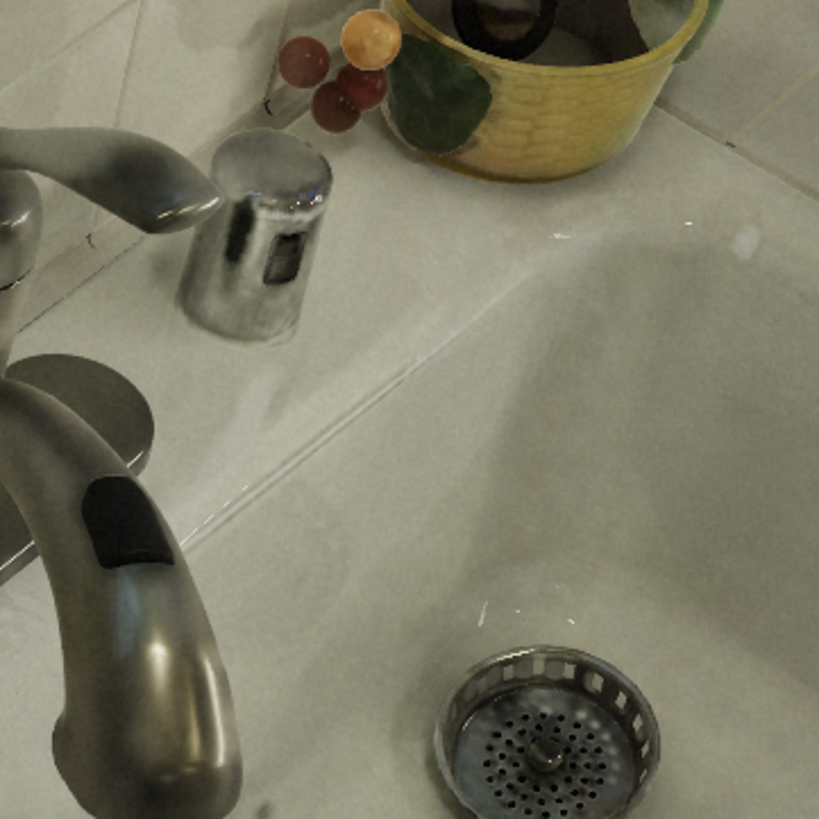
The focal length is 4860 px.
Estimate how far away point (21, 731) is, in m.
1.58
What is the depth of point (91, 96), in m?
1.68
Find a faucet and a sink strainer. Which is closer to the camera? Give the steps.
Faucet: pixel (141, 747), depth ≈ 131.3 cm
Sink strainer: pixel (568, 731), depth ≈ 186.5 cm
Depths: 131.3 < 186.5
Closer: faucet
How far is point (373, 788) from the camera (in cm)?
184.3
